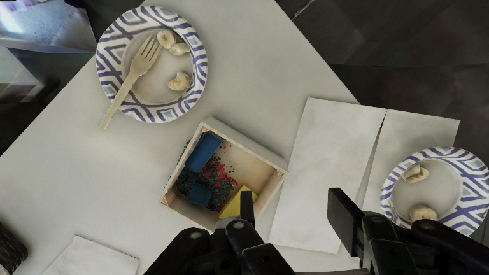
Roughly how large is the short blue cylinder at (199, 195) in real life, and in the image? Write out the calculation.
Real size ≈ 2.8 cm
Endpoints: (197, 203), (203, 185)
Size in pixels = √((203 − 197)² + (203 − 185)²) = 19 px
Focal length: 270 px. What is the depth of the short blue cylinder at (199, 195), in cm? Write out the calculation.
Depth = focal length × real size ÷ size in pixels = 270 × 2.8 ÷ 19 = 39.8 cm
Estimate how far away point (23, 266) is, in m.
0.47
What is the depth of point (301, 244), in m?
0.43
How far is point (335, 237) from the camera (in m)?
0.43
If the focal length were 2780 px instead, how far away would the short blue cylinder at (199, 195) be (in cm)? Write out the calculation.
Depth = focal length × real size ÷ size in pixels = 2780 × 2.8 ÷ 19 = 409.7 cm
